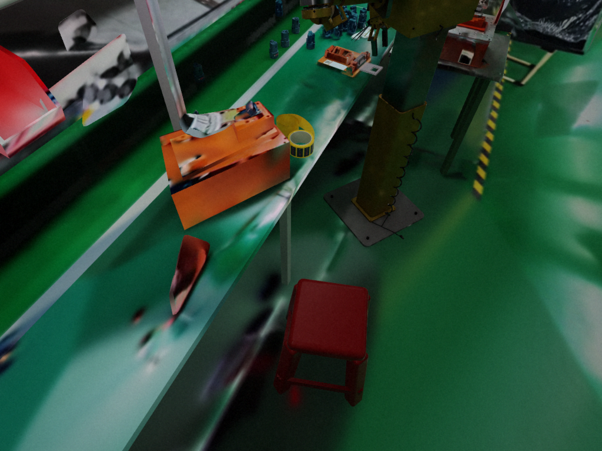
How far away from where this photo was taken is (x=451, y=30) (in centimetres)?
178.8

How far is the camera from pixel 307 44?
183.6 cm

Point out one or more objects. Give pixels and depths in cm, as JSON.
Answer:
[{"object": "orange jig", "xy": [347, 57], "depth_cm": 173.4}, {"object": "yellow label roll", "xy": [289, 120], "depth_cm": 145.2}]

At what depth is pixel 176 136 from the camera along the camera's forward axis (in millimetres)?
1151

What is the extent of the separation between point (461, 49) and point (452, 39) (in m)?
0.063

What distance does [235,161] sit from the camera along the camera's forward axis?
108.8cm

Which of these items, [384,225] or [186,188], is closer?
[186,188]

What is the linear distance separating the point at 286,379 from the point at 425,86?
1.310 m

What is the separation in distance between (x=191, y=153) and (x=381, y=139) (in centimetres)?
97.6

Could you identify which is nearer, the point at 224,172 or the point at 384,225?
the point at 224,172

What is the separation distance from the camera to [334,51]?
1.801m

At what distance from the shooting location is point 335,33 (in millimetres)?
1949

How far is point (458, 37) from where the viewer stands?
179.4 cm

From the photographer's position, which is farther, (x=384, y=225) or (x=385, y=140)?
(x=384, y=225)

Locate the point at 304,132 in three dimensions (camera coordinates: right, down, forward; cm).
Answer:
(1.4, -34.9, 137.2)

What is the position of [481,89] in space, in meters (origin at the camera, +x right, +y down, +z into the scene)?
(0.943, -0.712, 1.915)

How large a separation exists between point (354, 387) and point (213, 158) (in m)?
0.974

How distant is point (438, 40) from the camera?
1.361m
